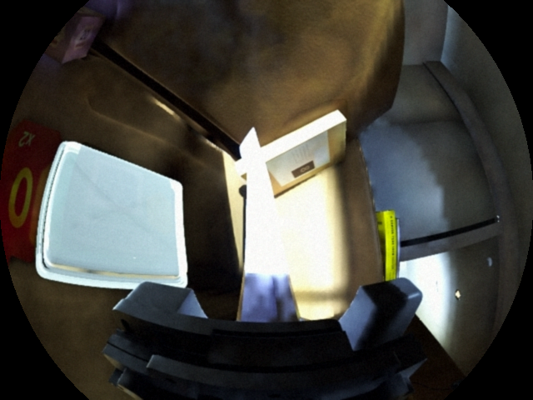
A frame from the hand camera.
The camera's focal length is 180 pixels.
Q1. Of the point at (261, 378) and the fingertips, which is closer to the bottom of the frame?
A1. The point at (261, 378)

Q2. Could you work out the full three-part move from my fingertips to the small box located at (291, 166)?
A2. Right: 4.3cm, up: 11.7cm and forward: 27.8cm

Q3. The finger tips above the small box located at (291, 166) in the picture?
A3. No

